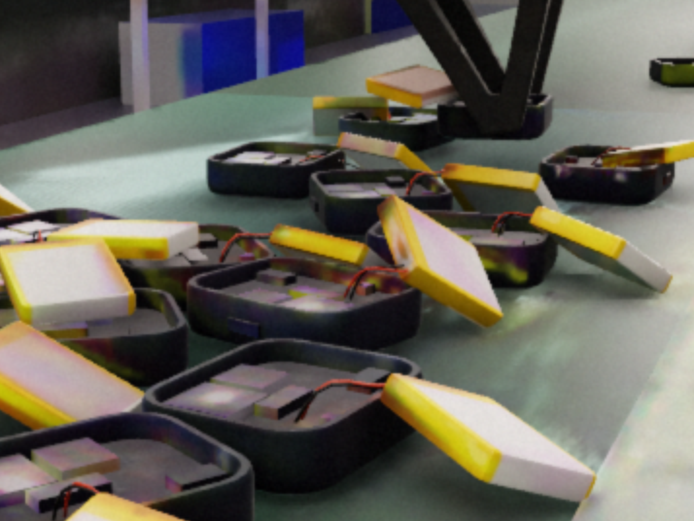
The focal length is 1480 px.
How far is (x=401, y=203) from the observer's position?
0.367 metres

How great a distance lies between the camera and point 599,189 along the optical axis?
1.683ft

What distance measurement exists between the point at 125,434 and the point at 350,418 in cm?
4.1

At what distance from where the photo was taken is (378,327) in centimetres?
34.3

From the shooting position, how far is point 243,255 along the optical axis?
0.396 metres

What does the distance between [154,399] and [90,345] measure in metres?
0.043

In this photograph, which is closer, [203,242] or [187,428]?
[187,428]

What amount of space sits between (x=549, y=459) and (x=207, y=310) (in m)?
0.120

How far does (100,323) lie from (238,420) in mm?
85

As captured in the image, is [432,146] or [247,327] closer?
[247,327]

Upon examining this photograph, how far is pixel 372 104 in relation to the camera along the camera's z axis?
64.8 centimetres

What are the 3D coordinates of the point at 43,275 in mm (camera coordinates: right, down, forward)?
(-71, 3, 342)

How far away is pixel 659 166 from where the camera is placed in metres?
0.519

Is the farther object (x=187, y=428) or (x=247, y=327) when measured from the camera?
(x=247, y=327)

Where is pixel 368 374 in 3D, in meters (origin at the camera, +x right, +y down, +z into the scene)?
(0.004, 0.023, 0.296)

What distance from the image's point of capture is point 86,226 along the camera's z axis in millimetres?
391

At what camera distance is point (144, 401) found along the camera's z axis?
0.900 feet

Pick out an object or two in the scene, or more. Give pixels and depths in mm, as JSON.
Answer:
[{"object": "black circuit board case", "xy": [451, 121], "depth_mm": 567}]
